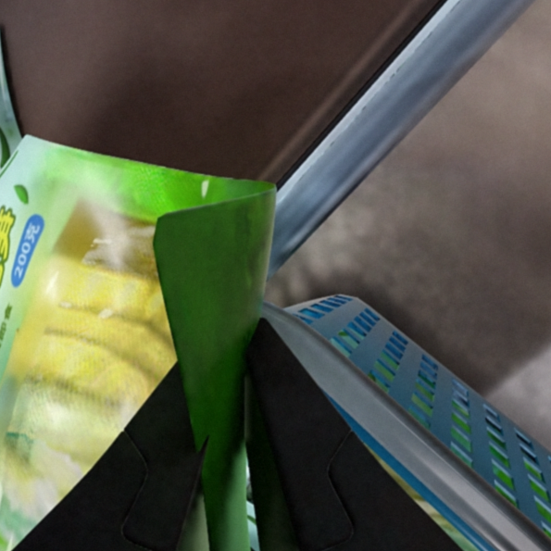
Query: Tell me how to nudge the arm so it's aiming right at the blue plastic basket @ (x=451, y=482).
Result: 6.7 cm right; 7.9 cm down
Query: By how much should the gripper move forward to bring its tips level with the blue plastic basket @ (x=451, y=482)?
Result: 3.1 cm
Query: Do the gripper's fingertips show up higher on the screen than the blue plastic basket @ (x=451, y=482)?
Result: yes
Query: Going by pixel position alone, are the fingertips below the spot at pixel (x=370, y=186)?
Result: yes
